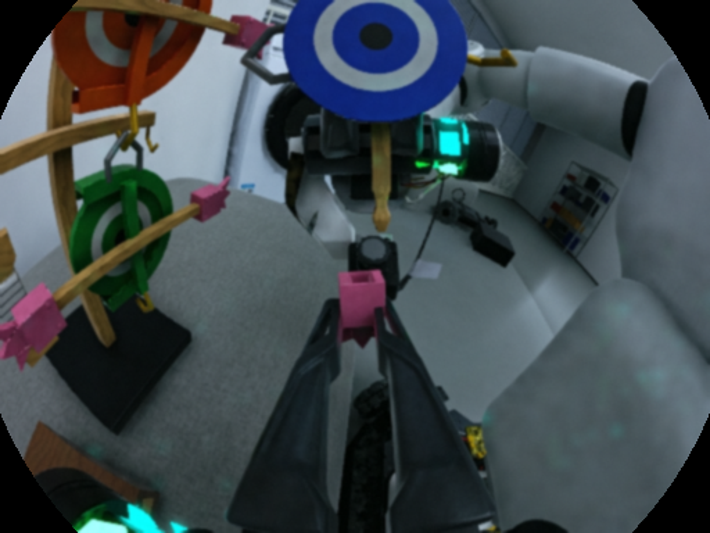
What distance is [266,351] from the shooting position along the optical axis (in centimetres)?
26.4

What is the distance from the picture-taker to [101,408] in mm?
116

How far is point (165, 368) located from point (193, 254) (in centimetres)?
18.2

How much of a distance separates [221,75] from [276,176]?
533mm

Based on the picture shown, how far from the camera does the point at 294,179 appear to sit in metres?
0.151

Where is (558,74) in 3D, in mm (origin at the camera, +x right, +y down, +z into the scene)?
(181, -171, 141)

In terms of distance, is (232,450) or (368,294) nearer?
(368,294)

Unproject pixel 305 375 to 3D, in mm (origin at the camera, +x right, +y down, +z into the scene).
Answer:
(-13, 28, 63)

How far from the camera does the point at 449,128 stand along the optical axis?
5.36 inches

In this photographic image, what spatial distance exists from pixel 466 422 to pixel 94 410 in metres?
0.680

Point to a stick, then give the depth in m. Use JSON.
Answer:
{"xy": [384, 147], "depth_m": 0.064}

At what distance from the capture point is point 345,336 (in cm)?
9.6

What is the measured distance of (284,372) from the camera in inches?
10.13

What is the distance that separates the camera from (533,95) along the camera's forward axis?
17.4 centimetres

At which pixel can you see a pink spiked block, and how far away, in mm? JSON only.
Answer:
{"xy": [357, 289], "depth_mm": 85}

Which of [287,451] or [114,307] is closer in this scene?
[287,451]

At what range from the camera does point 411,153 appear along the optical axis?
0.408ft

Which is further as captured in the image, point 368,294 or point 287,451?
point 368,294

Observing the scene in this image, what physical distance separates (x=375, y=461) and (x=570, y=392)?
44.7 cm
